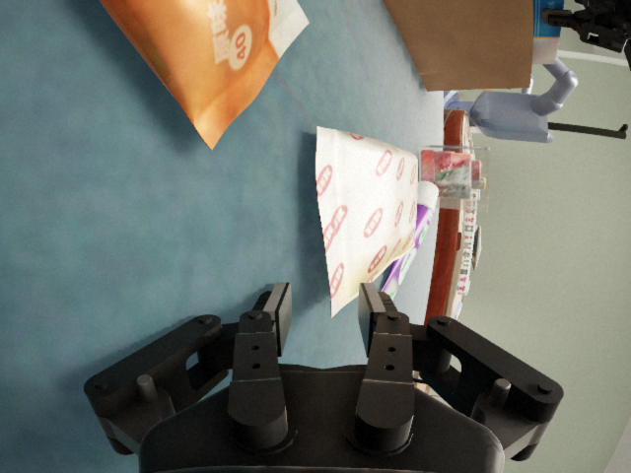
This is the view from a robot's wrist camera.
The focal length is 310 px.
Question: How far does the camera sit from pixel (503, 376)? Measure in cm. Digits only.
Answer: 7

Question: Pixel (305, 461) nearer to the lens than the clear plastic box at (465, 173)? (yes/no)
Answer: Yes

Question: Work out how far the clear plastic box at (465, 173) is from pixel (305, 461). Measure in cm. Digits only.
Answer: 40

